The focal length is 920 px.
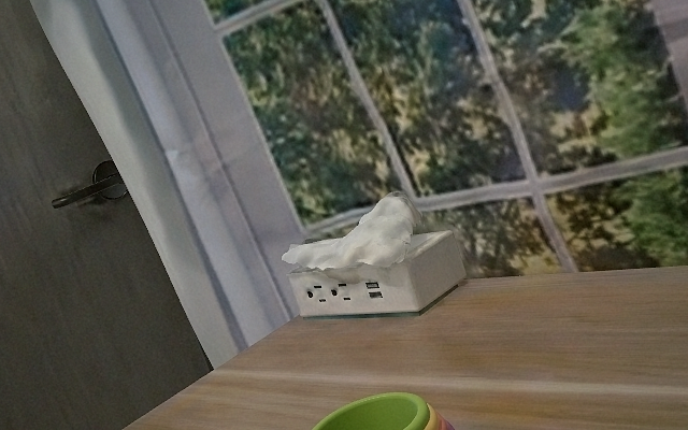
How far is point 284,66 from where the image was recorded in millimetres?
816

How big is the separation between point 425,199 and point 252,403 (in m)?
0.231

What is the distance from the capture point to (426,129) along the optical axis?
0.739m

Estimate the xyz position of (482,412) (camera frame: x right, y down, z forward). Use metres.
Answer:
(0.079, 0.113, 0.527)

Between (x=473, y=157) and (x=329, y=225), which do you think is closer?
(x=473, y=157)

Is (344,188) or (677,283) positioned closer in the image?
(677,283)

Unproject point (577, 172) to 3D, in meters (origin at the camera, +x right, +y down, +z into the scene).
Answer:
(0.168, -0.030, 0.660)

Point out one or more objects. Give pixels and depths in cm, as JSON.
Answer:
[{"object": "white tissues", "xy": [389, 225], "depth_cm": 73.9}]

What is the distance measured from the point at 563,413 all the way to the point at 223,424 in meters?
0.255

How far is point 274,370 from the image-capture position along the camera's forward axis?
2.344 feet

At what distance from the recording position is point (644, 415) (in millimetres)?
464

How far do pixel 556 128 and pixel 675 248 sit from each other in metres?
0.118

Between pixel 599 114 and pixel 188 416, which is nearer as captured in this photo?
pixel 599 114

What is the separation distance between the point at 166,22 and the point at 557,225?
1.358ft

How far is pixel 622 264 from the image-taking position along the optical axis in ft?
2.226

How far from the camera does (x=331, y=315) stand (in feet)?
2.587

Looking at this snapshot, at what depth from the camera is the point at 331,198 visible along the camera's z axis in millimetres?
852

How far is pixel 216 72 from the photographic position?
85.7 centimetres
